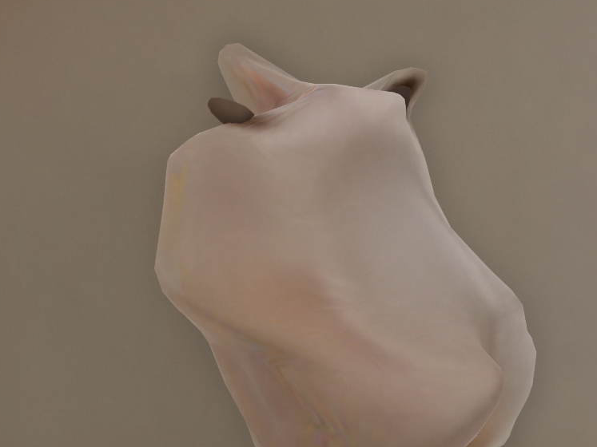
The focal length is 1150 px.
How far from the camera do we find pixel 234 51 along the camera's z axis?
141mm

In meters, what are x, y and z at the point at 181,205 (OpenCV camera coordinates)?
(-0.011, -0.002, 0.111)

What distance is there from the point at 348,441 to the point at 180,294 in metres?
0.022

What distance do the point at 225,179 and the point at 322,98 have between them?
0.015 m

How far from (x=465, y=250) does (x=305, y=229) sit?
1.9cm

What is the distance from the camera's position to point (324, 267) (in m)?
0.111

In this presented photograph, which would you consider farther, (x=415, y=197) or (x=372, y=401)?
(x=415, y=197)

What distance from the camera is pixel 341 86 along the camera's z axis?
121mm

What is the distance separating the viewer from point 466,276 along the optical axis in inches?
4.60

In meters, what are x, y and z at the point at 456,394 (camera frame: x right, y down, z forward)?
(0.013, 0.014, 0.095)

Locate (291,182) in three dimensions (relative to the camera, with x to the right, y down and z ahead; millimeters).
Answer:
(-1, -4, 113)

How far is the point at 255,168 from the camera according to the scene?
0.371ft

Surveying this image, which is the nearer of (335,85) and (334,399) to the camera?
(334,399)

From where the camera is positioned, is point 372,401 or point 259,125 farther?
point 259,125

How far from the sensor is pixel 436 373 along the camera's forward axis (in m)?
0.098

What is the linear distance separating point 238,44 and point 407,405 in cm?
6.4

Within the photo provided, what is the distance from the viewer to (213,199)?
0.362ft

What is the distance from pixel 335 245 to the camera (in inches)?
4.44

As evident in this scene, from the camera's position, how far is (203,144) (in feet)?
0.371
